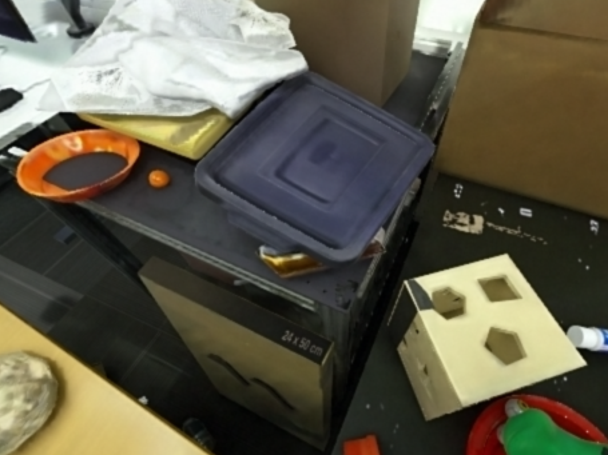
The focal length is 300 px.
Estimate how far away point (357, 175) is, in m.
0.469
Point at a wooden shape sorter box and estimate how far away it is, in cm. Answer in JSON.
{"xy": [495, 352], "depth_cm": 43.2}
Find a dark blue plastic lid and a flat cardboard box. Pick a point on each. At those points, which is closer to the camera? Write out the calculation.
Dark blue plastic lid: at (313, 155), depth: about 47.1 cm
Flat cardboard box: at (262, 380), depth: about 73.5 cm
Compare the depths: 47.1 < 73.5
Closer: dark blue plastic lid
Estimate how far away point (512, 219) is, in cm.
58.3
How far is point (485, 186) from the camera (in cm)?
63.2
